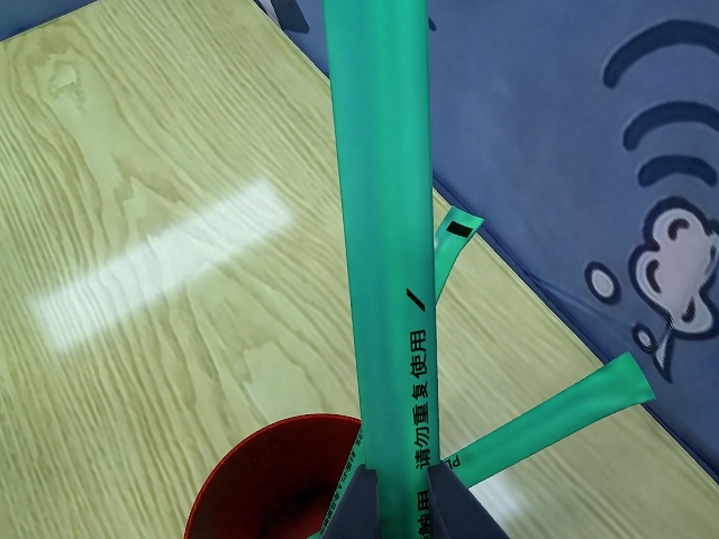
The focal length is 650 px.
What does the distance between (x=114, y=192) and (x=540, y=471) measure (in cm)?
34.1

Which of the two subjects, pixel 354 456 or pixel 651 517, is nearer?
pixel 354 456

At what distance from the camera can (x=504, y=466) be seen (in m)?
0.212

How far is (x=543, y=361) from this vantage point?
390mm

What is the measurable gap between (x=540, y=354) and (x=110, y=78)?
40.0 cm

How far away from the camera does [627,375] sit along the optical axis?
0.597ft

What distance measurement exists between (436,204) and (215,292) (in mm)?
161

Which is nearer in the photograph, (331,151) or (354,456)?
(354,456)

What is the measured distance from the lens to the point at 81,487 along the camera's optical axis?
0.361 meters

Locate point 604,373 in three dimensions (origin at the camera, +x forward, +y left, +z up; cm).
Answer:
(18.6, -7.0, -3.0)

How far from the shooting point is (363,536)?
0.271 ft

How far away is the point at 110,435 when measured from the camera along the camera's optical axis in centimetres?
37.6

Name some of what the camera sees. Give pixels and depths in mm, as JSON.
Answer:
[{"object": "green straw", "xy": [390, 353], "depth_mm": 97}]

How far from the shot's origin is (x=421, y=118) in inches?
3.32

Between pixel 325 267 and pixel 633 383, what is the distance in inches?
10.61

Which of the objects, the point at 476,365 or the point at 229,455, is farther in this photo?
the point at 476,365

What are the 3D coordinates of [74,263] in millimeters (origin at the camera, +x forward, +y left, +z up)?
(439, 192, 4)

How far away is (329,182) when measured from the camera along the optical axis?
46.7cm
